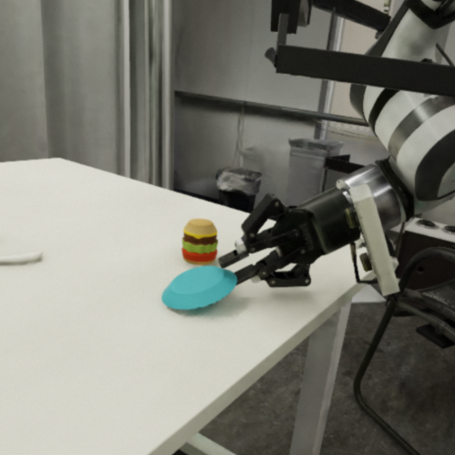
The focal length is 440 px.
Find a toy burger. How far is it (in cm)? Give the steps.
Location: (205, 232)
Opposite edges: (199, 218), (199, 265)
Size in pixels = 265 - 218 = 47 px
Actual size ≈ 6.9 cm
Depth = focal length * actual size / size in pixels = 440 * 6.9 / 47 = 64.6 cm
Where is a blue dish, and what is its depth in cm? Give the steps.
Location: (202, 287)
Opposite edges: (161, 296), (237, 277)
Size in pixels = sqrt((237 - 161)^2 + (296 - 277)^2) = 78 px
Actual size ≈ 9.6 cm
Depth = focal length * actual size / size in pixels = 440 * 9.6 / 78 = 54.2 cm
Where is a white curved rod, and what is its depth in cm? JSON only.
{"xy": [15, 258], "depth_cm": 57.9}
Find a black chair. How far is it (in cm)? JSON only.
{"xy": [442, 335], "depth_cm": 137.8}
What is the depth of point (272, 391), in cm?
166.3
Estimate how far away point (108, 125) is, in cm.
202.9
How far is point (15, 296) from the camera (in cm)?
50.8
